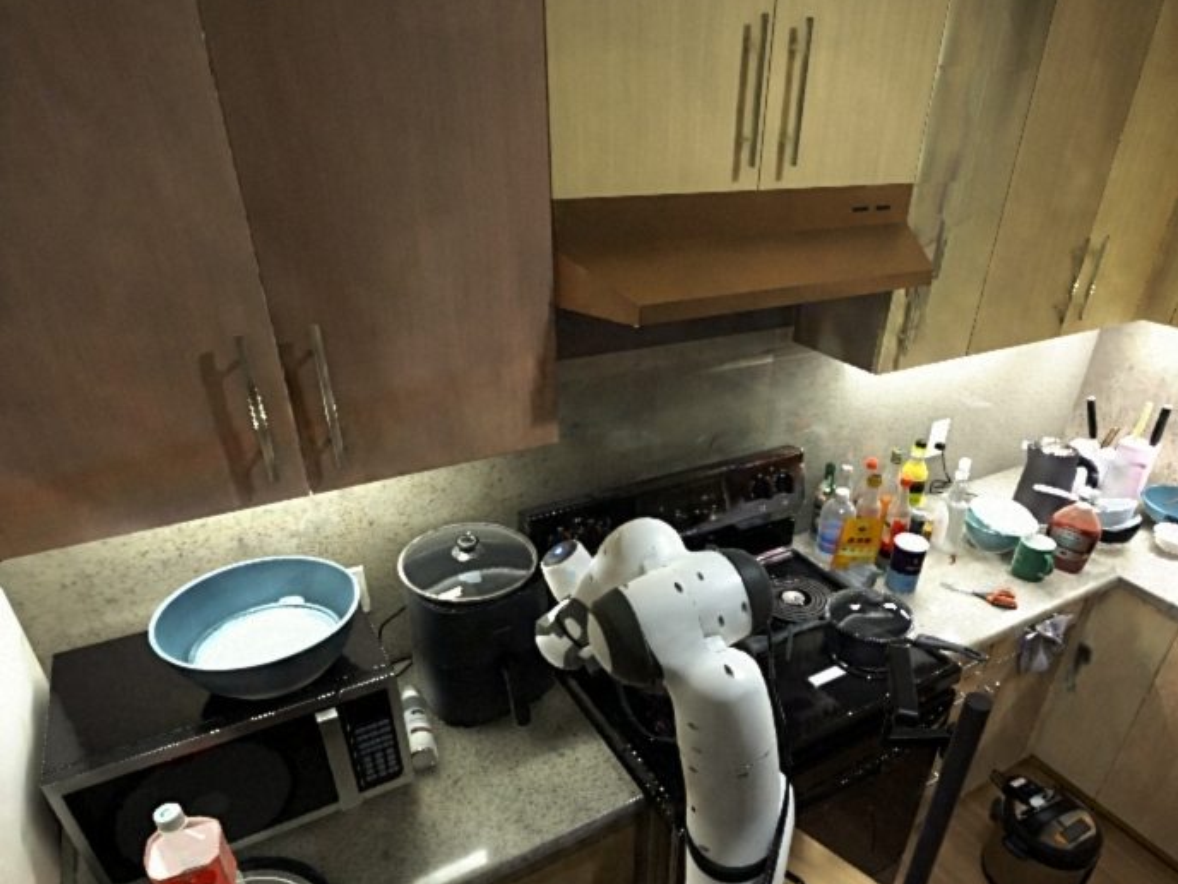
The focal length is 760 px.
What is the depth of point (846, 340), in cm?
172.0
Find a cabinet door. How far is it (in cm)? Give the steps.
Location: (446, 107)
Edge pixels: (241, 196), (547, 131)
Size in pixels = √((547 − 241)² + (196 − 131)²) = 313 px
Physical size ≈ 40.7 cm
Depth = focal length × physical size / size in pixels = 760 × 40.7 / 313 = 98.8 cm
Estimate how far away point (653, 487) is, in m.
1.720
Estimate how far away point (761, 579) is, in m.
0.847
